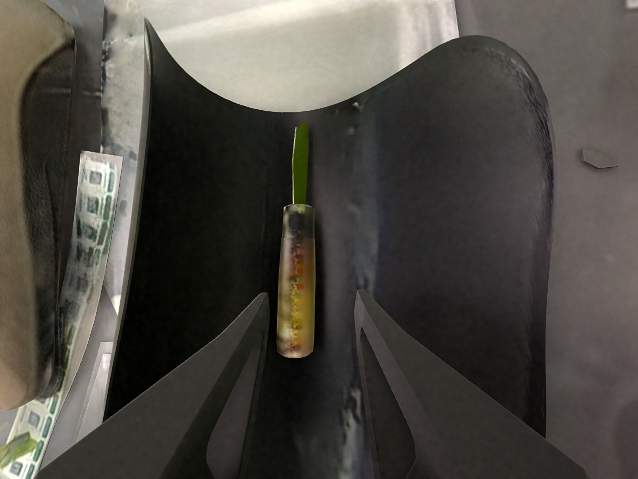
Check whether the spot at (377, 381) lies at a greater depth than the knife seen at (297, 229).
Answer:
No.
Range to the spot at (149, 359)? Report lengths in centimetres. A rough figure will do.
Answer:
14
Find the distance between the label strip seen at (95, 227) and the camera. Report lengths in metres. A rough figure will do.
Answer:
0.22
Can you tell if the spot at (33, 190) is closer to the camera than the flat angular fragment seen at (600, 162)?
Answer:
No.
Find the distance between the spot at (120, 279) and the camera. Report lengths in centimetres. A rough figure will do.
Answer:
22
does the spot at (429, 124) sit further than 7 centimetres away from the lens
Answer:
Yes.
